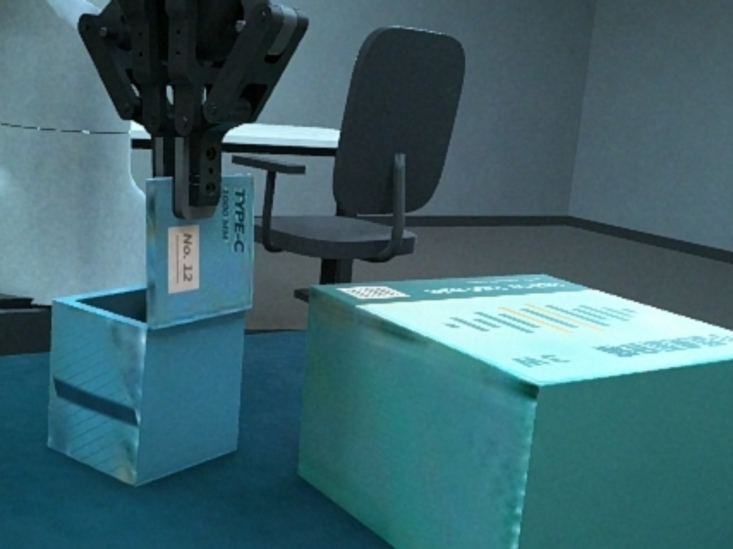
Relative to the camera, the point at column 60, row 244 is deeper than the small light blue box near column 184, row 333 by thirty-one centimetres.
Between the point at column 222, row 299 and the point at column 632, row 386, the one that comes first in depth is the point at column 632, row 386.
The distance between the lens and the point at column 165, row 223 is forty-five centimetres.
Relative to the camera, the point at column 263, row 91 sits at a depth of forty-three centimetres.
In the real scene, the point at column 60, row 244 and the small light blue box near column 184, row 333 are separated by thirty-five centimetres, point to point.
